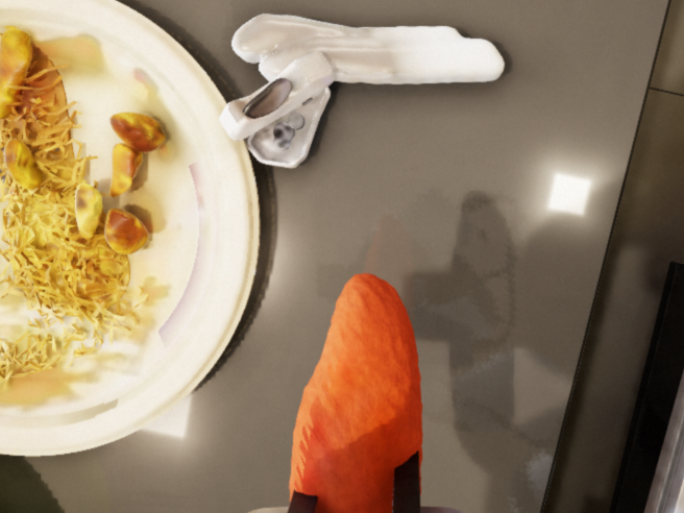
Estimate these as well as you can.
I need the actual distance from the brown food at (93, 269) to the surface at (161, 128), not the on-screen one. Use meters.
Straight line: 0.076m.

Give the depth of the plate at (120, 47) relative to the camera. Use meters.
Looks like 0.307m.

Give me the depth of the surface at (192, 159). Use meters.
Estimated at 0.318m.

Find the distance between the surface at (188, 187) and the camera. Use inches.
I'd say 12.8in.

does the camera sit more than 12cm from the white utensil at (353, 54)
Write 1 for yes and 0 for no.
1

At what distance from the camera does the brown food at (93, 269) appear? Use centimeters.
Maybe 32.4cm.

